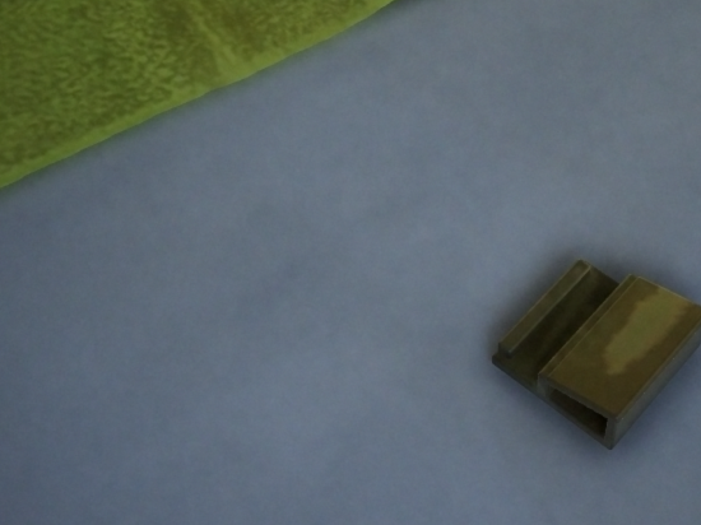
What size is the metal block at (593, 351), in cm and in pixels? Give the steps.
Actual size ≈ 4.5 cm
Endpoints: (552, 407), (647, 279)
Size in pixels = √((647 − 552)² + (407 − 279)²) = 159 px
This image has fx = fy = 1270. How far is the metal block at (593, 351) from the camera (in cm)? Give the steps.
Distance = focal length × actual size / size in pixels = 1270 × 4.5 / 159 = 35.9 cm
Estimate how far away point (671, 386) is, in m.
0.353
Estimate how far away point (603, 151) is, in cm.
40.4
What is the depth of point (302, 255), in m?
0.381
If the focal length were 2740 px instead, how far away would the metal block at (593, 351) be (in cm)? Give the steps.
Distance = focal length × actual size / size in pixels = 2740 × 4.5 / 159 = 77.5 cm
